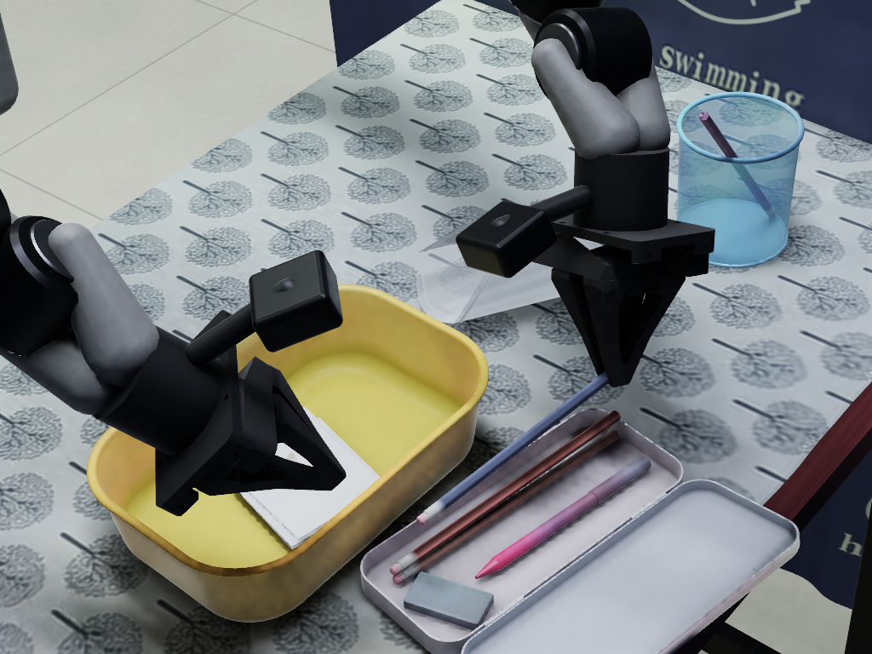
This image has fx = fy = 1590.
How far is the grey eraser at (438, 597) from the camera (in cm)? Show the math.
True size ≈ 4.9 cm
Endpoints: (409, 588), (487, 613)
Apparent size = √((487 - 409)² + (613 - 588)²) = 82 px
Depth = focal length · true size / apparent size = 1590 · 4.9 / 82 = 95.0 cm
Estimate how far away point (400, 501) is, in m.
0.977
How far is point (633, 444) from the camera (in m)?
1.031
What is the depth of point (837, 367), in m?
1.084
